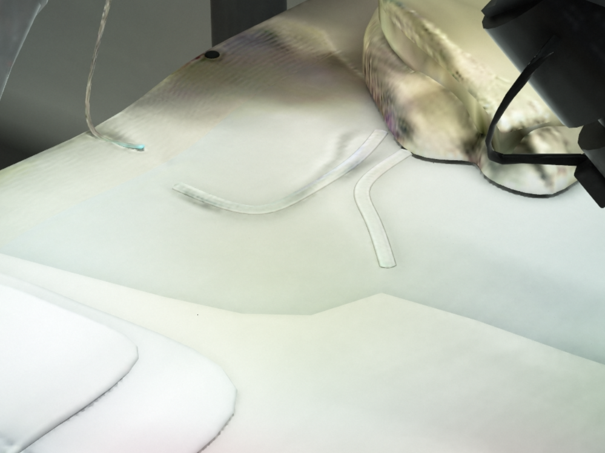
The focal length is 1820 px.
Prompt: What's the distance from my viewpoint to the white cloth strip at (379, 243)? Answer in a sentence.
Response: Its depth is about 87.7 cm.

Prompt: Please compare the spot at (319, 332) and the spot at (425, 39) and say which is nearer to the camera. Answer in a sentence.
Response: That would be the spot at (319, 332).

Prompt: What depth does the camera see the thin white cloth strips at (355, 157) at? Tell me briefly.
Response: 94.6 cm, roughly.

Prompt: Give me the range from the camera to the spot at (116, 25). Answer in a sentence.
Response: That's 203.6 cm.

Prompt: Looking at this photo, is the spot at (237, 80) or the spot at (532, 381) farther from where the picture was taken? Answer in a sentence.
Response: That would be the spot at (237, 80).

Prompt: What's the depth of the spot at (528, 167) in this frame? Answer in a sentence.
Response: It's 91.0 cm away.

